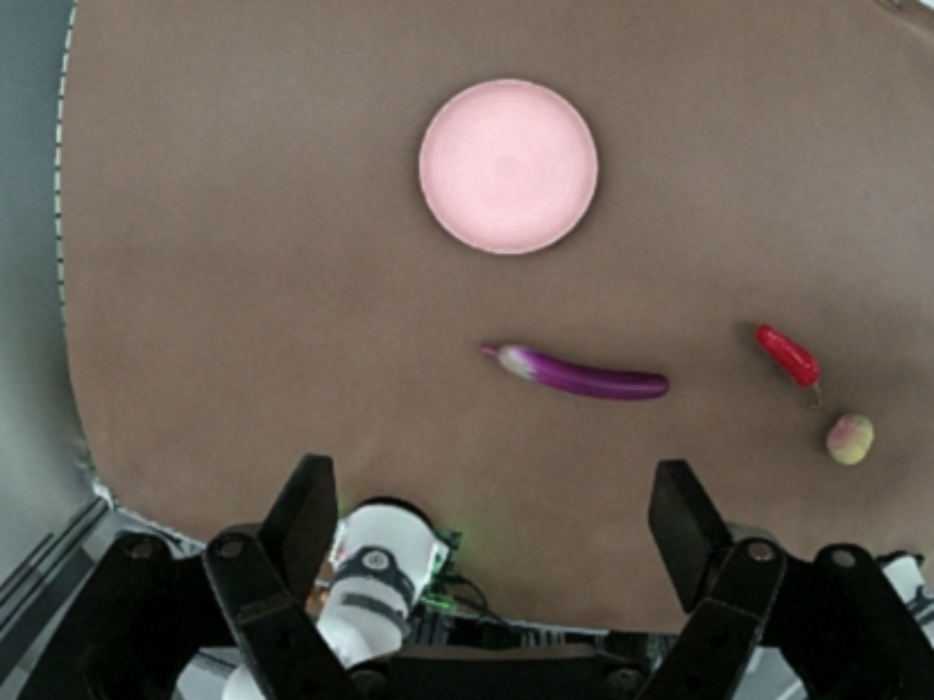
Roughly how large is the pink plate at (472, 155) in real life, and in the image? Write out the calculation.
Real size: about 20.1 cm
Edges: (419, 166), (597, 166)
Size in the image = 597 - 419 = 178 px
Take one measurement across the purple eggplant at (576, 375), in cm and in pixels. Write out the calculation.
Real size: about 22.0 cm
Edges: (496, 358), (663, 394)
Size in the image = sqrt((663 - 496)^2 + (394 - 358)^2) = 171 px
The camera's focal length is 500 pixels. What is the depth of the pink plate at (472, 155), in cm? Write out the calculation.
Distance from the camera = focal length * real size / size in the image = 500 * 20.1 / 178 = 56.5 cm
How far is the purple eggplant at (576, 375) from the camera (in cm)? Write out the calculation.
Distance from the camera = focal length * real size / size in the image = 500 * 22.0 / 171 = 64.3 cm
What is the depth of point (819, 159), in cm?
51.8
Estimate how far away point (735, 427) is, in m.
0.663
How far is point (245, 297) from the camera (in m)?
0.636
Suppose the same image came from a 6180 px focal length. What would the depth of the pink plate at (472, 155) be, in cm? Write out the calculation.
Distance from the camera = focal length * real size / size in the image = 6180 * 20.1 / 178 = 697.9 cm
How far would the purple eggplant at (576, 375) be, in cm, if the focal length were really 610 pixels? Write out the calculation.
Distance from the camera = focal length * real size / size in the image = 610 * 22.0 / 171 = 78.5 cm
